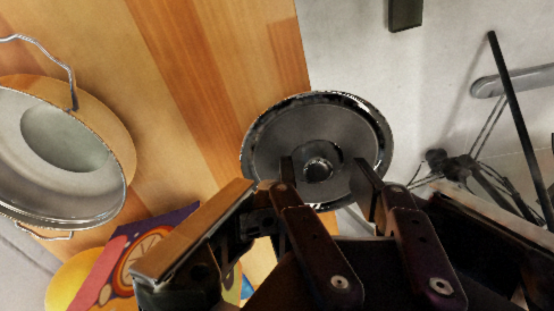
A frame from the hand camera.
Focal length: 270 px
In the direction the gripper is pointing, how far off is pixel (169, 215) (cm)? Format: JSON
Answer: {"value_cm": 0.8}
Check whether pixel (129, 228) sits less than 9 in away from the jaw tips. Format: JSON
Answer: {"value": true}
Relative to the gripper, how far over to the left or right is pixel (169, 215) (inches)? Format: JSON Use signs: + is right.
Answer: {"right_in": -4.1}
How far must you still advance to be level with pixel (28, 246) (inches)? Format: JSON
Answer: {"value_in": 0.7}
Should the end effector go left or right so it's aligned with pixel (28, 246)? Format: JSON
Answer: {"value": "left"}
